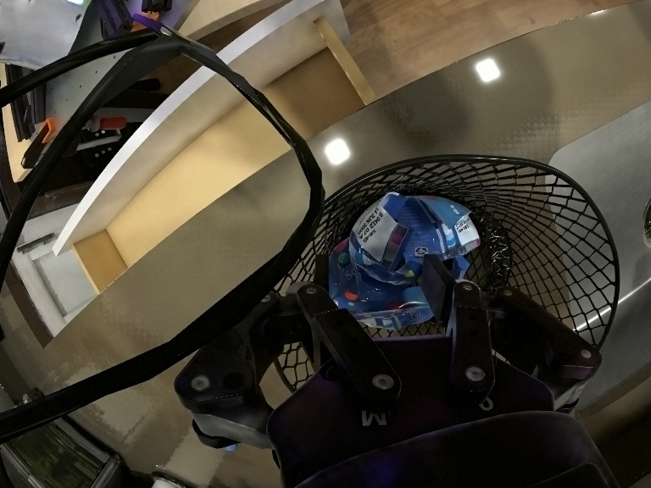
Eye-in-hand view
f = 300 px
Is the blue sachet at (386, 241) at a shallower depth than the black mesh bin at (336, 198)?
Nope.
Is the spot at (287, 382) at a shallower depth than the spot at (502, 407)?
Nope.
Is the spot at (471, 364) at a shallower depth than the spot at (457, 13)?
Yep.
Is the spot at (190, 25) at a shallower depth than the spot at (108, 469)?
Yep.
